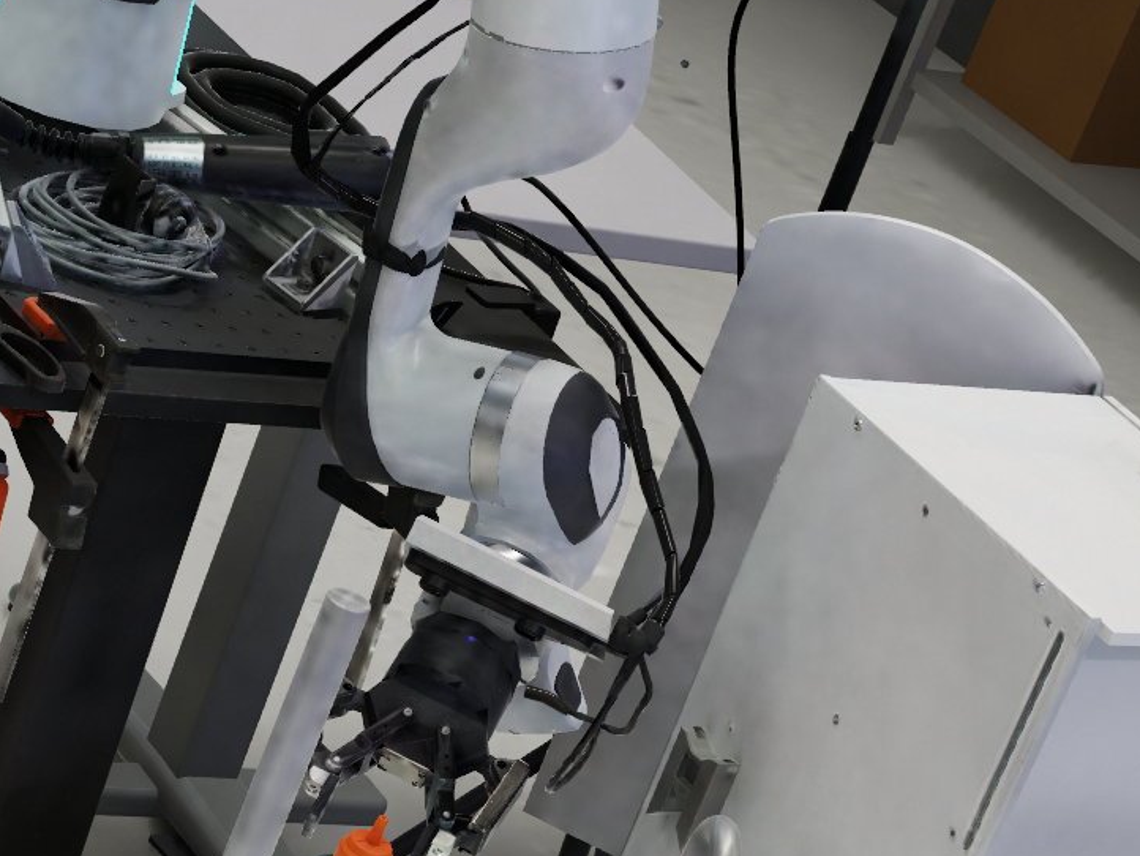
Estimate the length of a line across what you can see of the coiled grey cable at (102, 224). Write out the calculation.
Actual span ≈ 13.9 cm
Edges: (9, 193), (215, 262)
Span in pixels = √((215 − 9)² + (262 − 193)²) = 217 px
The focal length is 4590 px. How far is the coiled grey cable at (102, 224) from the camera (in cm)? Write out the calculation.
Distance = focal length × actual span ÷ span in pixels = 4590 × 13.9 ÷ 217 = 294.0 cm
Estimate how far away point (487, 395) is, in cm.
278.4
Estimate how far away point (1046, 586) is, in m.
2.716
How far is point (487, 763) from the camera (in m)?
2.793
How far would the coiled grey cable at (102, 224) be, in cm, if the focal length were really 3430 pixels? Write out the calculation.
Distance = focal length × actual span ÷ span in pixels = 3430 × 13.9 ÷ 217 = 219.7 cm
